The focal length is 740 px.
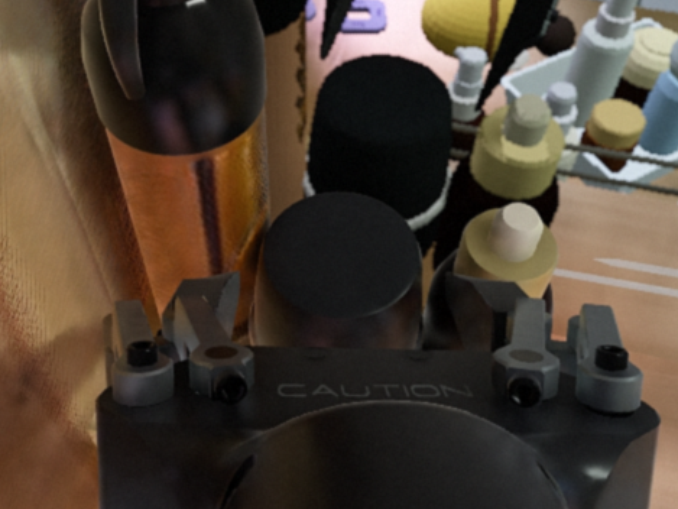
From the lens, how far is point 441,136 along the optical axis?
0.24 meters

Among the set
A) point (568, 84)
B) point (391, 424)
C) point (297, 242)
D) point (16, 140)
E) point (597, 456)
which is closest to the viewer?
point (391, 424)

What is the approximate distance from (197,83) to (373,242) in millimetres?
84

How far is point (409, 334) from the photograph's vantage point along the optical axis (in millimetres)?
251

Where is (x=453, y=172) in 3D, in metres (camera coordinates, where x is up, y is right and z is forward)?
(0.028, 0.039, 0.256)

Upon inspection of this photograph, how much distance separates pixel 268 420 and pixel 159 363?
0.81 inches

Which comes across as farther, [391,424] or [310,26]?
[310,26]

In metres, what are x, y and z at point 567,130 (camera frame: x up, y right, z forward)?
(0.038, 0.071, 0.231)

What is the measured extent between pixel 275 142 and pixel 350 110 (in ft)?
0.11

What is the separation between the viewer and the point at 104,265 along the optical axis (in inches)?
10.58

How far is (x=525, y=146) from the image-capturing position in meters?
0.24

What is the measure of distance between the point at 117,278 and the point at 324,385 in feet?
0.58

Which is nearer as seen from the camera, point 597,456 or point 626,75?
point 597,456

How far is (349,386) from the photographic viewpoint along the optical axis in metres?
0.13

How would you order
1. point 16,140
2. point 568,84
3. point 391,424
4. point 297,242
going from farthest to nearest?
point 297,242
point 568,84
point 16,140
point 391,424

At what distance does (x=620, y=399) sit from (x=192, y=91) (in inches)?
4.87

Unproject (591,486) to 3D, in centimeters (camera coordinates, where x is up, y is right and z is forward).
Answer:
(-3.4, 3.7, 11.1)

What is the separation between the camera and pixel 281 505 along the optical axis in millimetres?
80

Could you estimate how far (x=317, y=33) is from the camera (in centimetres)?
22.2

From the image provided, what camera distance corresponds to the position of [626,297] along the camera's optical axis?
0.949 feet

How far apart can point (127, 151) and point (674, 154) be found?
0.16 meters

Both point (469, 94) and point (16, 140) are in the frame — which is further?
point (469, 94)

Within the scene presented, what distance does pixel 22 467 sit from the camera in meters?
0.24
